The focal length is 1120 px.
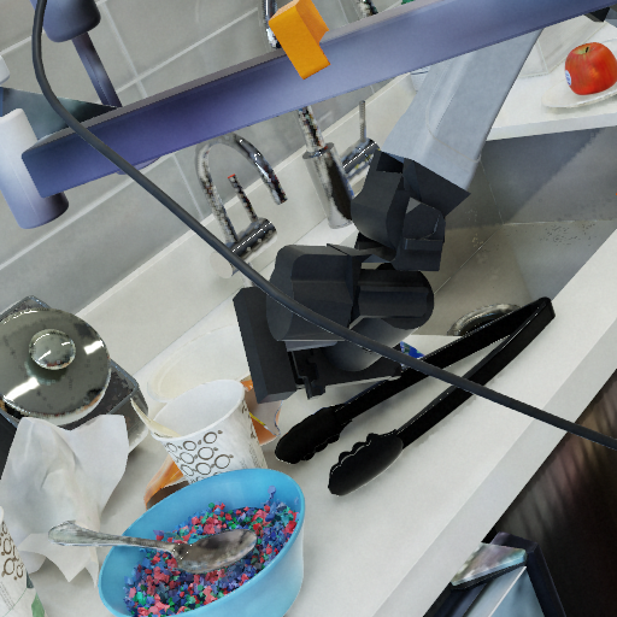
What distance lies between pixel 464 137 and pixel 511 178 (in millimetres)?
914

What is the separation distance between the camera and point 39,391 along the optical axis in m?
1.06

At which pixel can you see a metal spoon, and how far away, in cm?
(218, 553), 87.1 cm

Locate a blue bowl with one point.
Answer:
(271,601)

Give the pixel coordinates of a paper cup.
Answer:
(217, 438)

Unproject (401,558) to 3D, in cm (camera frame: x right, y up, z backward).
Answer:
(7.2, -19.3, -86.7)

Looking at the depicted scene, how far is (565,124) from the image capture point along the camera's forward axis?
63.39 inches

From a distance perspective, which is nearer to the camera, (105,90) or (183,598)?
(105,90)

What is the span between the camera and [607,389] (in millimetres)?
1072

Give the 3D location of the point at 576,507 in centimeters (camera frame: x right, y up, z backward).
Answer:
(24.8, -18.4, -103.5)

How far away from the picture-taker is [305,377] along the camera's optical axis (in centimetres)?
93.2

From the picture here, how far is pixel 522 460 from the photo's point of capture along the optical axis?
95.5 centimetres

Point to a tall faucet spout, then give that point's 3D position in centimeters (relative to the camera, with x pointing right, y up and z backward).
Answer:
(310,131), at (0.2, 24.0, -152.2)

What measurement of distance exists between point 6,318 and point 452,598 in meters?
0.51

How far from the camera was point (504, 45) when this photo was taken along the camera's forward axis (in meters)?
0.83

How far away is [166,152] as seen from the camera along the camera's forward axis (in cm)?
56.4

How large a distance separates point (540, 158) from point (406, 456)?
812 mm

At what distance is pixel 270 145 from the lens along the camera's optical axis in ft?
5.15

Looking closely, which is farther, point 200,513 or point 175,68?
point 175,68

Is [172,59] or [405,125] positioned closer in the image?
[405,125]

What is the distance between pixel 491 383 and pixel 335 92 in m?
0.56
